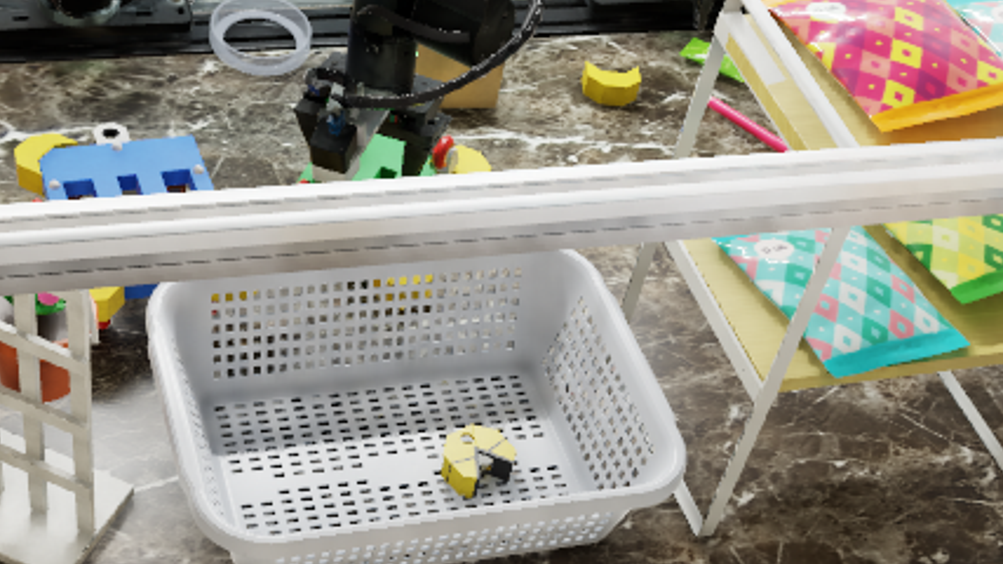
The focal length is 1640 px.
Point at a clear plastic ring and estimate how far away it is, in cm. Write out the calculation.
Location: (238, 5)
Edge pixels: (209, 35), (311, 35)
Size in pixels = 311 − 209 = 102 px
Actual size ≈ 10.0 cm
Distance = focal length × actual size ÷ size in pixels = 1640 × 10.0 ÷ 102 = 160.8 cm
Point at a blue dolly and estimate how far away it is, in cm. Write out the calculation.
Location: (92, 165)
Edge pixels: (40, 164), (199, 154)
Size in pixels = √((199 − 40)² + (164 − 154)²) = 159 px
Actual size ≈ 13.0 cm
Distance = focal length × actual size ÷ size in pixels = 1640 × 13.0 ÷ 159 = 134.1 cm
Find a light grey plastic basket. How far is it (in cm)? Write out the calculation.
Location: (189, 313)
Edge pixels: (169, 443), (652, 374)
Size in pixels = √((652 − 169)² + (443 − 374)²) = 488 px
Actual size ≈ 35.9 cm
Distance = focal length × actual size ÷ size in pixels = 1640 × 35.9 ÷ 488 = 120.6 cm
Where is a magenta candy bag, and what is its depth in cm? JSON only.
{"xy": [921, 66], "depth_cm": 105.6}
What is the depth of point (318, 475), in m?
1.230
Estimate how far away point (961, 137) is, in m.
1.054
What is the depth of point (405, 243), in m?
0.800
